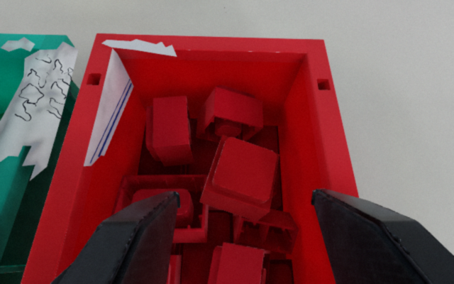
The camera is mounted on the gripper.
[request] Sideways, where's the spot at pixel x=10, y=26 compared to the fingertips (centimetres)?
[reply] 21.2 centimetres to the left
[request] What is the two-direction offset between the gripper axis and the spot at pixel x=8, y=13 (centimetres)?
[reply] 22.0 centimetres to the left, then 7.2 centimetres up
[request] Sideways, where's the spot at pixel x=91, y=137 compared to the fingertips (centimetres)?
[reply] 6.0 centimetres to the left
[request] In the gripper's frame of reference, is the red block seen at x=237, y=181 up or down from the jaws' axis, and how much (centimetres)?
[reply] 1.1 centimetres down
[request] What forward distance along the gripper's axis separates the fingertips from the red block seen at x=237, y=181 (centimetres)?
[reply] 3.2 centimetres
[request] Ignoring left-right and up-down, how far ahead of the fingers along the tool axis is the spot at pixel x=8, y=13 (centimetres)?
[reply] 21.2 centimetres
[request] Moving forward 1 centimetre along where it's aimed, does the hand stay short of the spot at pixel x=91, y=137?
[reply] yep
